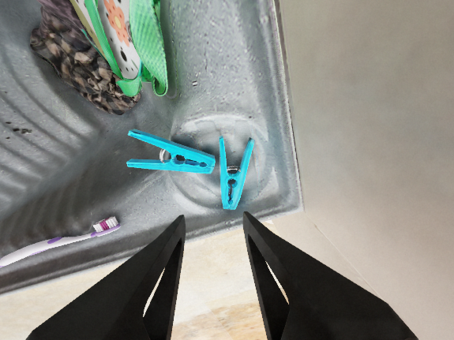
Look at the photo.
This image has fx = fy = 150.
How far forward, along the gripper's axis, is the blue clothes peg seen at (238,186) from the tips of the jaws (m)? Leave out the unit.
0.055
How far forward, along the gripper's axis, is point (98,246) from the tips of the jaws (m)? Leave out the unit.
0.059
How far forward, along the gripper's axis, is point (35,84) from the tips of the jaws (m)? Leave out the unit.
0.199
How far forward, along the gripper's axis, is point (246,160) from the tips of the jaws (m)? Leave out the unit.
0.056
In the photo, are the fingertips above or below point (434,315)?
above
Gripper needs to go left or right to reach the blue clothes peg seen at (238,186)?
right
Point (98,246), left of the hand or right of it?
left
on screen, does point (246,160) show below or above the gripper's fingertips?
above
